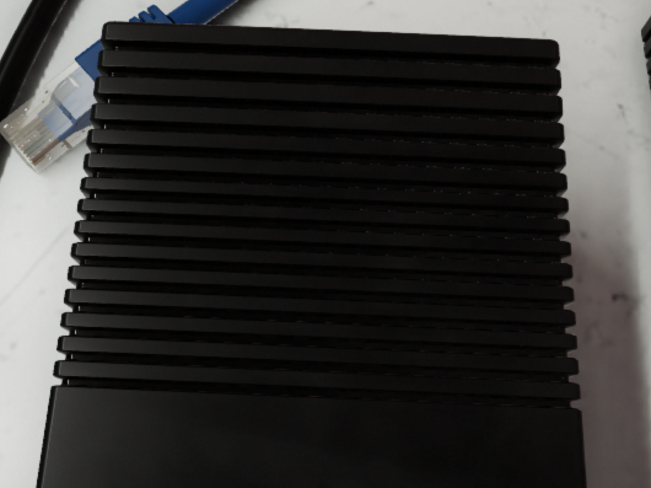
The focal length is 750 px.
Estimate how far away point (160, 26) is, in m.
0.108
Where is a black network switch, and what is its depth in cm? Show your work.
Location: (290, 449)
Endpoints: (58, 342), (576, 342)
Size in pixels = 576 - 58 = 518 px
Actual size: about 6.5 cm
Depth = focal length * actual size / size in pixels = 750 * 6.5 / 518 = 9.4 cm
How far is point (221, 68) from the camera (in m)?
0.107
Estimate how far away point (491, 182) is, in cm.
10.2
